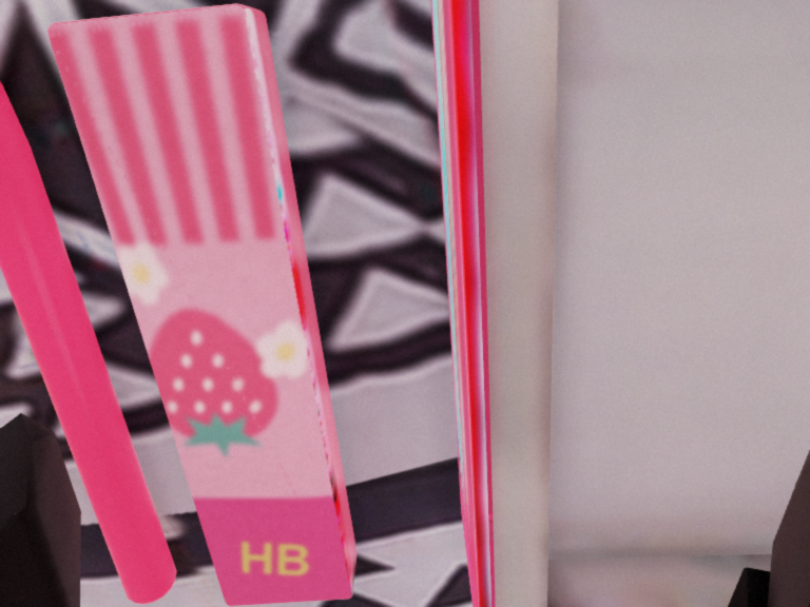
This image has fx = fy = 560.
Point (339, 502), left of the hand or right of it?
Left
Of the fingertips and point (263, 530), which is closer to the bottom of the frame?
Point (263, 530)
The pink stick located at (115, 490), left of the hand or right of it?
Left
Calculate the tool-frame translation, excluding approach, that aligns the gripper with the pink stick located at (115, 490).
Left by 3.4 inches; down by 2.6 inches
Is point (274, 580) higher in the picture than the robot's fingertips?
No
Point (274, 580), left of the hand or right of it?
Left
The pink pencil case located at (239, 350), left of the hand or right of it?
Left
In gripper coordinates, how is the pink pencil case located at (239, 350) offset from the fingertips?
Left by 1.7 inches; down by 0.7 inches; forward by 2.5 inches
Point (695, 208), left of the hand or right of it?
Right
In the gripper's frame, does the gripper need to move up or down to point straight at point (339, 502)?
Down
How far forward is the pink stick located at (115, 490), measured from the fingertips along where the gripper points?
2.5 inches
